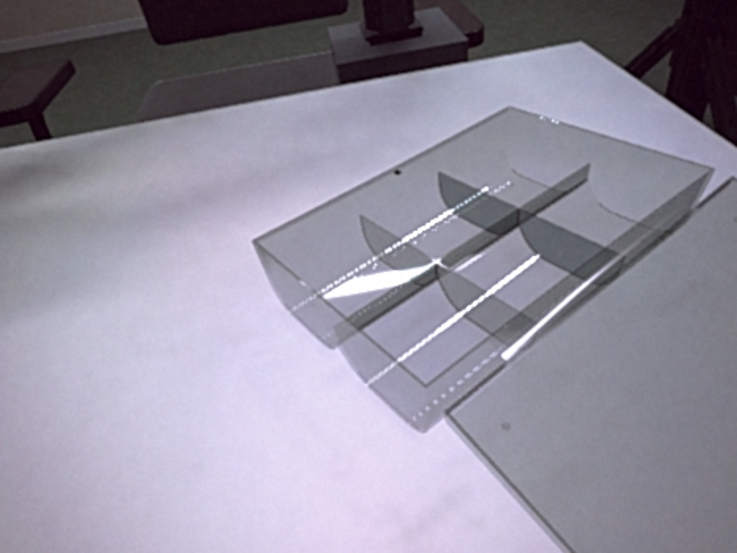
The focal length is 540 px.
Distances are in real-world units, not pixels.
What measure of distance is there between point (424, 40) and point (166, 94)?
28.36 inches

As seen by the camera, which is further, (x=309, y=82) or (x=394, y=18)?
(x=309, y=82)

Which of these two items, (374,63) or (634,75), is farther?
(634,75)

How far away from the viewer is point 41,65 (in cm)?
93.4

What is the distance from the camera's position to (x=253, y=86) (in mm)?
1083

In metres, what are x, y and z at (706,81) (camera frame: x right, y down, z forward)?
(0.859, -0.498, 1.382)

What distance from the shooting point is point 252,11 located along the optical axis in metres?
1.163

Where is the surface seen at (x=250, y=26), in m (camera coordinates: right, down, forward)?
(-0.257, -0.547, 1.182)

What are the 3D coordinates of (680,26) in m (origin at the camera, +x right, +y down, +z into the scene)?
(0.811, -0.652, 1.411)

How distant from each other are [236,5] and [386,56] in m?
0.742

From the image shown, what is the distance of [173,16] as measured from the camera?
3.771 ft

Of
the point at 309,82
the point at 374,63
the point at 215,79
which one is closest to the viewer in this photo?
the point at 374,63

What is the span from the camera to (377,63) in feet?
1.871

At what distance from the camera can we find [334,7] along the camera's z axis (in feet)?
3.863

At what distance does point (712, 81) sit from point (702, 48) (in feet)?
0.316

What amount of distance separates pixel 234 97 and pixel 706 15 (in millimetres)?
1151

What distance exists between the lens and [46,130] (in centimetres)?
93.2

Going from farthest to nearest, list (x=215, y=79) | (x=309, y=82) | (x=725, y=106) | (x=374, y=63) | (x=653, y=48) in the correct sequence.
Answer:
(x=653, y=48) → (x=725, y=106) → (x=215, y=79) → (x=309, y=82) → (x=374, y=63)

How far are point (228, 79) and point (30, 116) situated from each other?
427mm

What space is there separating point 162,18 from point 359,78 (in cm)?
78.9

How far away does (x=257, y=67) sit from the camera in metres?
1.168

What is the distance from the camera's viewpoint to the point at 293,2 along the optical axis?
1.161 metres

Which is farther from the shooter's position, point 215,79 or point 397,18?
point 215,79
